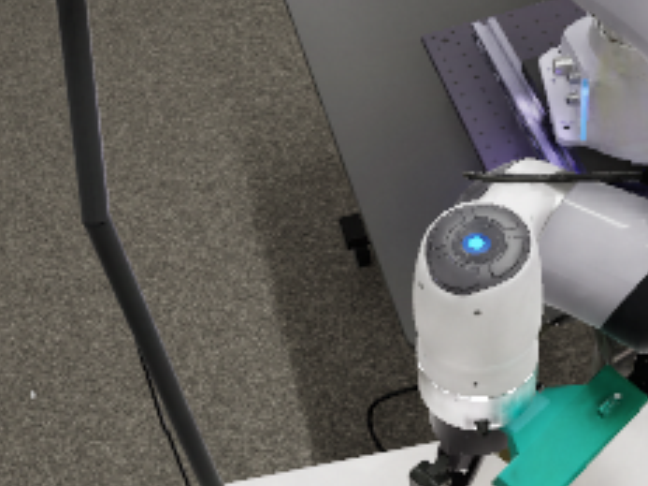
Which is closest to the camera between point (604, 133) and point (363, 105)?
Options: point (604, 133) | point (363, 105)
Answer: point (604, 133)
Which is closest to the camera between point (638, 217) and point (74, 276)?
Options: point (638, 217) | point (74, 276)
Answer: point (638, 217)
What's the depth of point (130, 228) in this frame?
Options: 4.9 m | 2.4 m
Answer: 2.4 m
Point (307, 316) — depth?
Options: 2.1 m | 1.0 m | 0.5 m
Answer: 2.1 m
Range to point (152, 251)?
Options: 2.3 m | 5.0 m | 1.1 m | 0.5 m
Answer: 2.3 m
